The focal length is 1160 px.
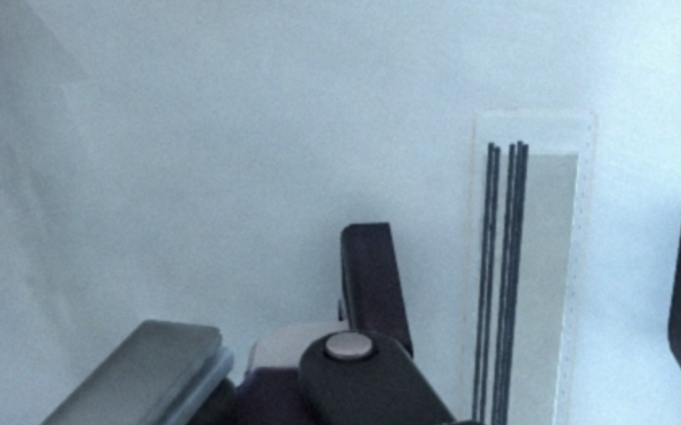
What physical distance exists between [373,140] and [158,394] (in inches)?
2.55

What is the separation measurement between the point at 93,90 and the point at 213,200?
2.3cm

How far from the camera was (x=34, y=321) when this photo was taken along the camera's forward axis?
6.77 inches

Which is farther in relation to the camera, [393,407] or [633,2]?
[633,2]

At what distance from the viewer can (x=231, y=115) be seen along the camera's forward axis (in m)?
0.16

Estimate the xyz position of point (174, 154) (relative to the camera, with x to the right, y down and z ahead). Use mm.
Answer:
(-23, -8, 162)

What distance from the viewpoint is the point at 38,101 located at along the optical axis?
6.25 inches

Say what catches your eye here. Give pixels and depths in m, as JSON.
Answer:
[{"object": "flat rectangular strip", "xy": [526, 339], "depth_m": 0.169}]

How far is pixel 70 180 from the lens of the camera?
0.536 feet

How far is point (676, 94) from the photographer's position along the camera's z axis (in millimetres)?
159

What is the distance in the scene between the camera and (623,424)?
179 mm

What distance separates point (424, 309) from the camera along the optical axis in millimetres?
171

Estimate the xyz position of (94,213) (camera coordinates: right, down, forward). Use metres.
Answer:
(-0.035, 0.000, 0.165)

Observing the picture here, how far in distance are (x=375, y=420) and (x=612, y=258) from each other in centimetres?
7.0

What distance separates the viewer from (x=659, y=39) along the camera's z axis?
0.16 m

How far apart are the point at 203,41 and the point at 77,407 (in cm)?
6.6

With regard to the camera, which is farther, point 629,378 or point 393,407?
point 629,378
